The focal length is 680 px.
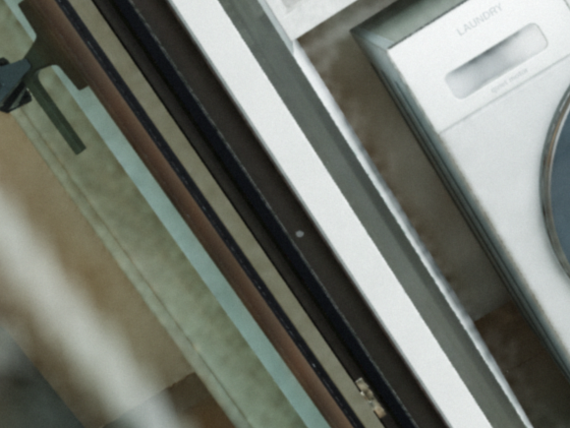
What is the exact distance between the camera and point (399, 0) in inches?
55.14

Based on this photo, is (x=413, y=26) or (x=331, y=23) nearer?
(x=413, y=26)

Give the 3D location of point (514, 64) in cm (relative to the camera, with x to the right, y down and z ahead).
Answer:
(30.8, -20.0, 88.5)

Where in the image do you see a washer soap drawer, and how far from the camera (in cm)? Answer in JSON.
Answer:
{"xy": [464, 69], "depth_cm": 89.1}

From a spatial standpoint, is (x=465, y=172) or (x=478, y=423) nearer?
(x=465, y=172)

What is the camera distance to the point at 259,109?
0.902 metres

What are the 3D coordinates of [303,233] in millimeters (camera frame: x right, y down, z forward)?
(26, 26, 941)

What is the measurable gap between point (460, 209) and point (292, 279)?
0.674 m

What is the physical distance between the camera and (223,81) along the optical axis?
87.7 centimetres

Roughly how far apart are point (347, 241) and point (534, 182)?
0.879 feet

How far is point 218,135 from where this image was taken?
0.892 m

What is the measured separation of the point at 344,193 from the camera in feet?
3.129

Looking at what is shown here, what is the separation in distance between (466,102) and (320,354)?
376 mm

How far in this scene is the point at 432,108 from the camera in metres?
0.893

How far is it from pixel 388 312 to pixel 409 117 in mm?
444

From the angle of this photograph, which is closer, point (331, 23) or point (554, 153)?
point (554, 153)

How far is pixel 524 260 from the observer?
94.5 cm

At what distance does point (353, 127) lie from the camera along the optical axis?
1653 mm
